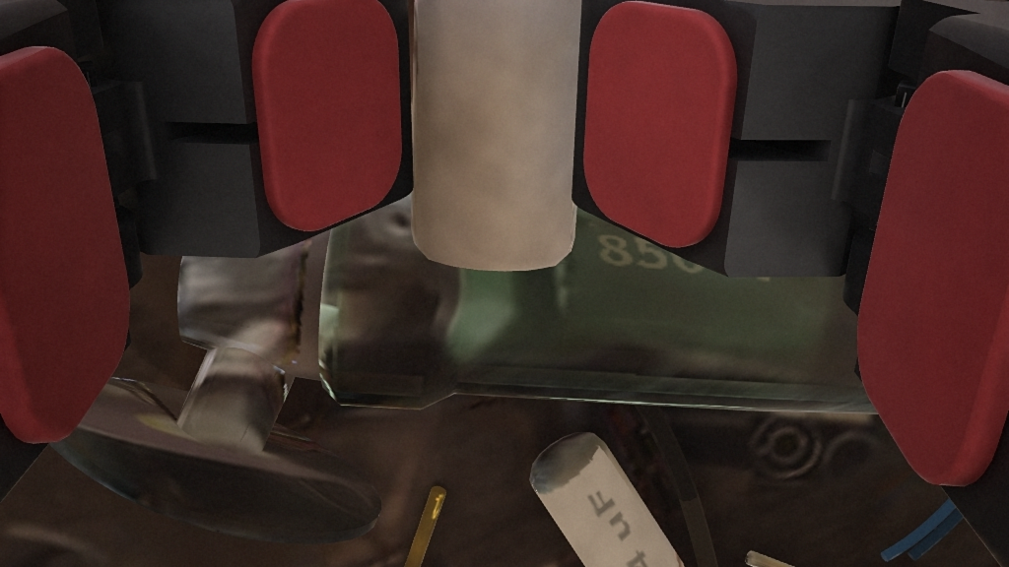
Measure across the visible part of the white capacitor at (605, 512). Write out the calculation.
Actual size ≈ 2.8 cm
Edge pixels: (566, 539), (636, 492)
Apparent size = √((636 − 566)² + (539 − 492)²) = 84 px
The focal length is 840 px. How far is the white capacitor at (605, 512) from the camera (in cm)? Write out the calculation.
Distance = focal length × actual size ÷ apparent size = 840 × 2.8 ÷ 84 = 28.0 cm
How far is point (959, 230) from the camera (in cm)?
7.0
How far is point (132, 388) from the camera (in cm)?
24.8
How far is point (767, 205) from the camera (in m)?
0.117
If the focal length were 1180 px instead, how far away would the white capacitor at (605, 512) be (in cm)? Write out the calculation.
Distance = focal length × actual size ÷ apparent size = 1180 × 2.8 ÷ 84 = 39.3 cm
